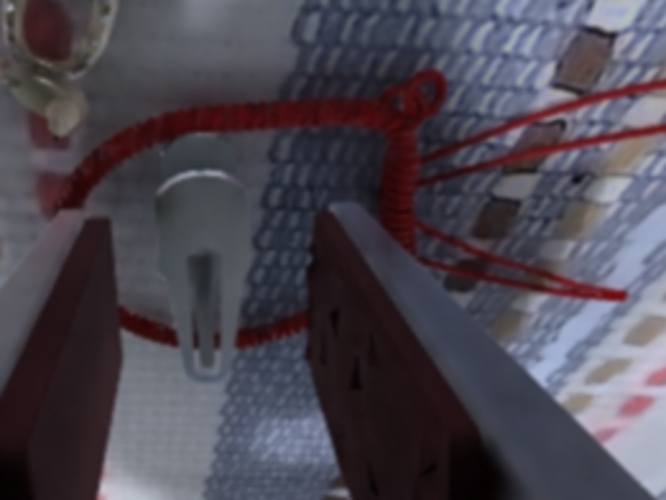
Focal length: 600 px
Q: depth from camera for the red string bracelet at <396, 151>
A: 87 mm
Q: Which is nearer in depth, pixel <85, 281> or pixel <174, 116>?
A: pixel <85, 281>
Q: Can you tell how much farther the camera is from pixel <182, 304> than from pixel <65, 213>?
A: 22 mm
Q: How far is the metallic hair clip at <218, 200> from where the picture was taken?
A: 73 mm
Q: What distance is pixel <174, 200> from the camera at?
A: 72 mm
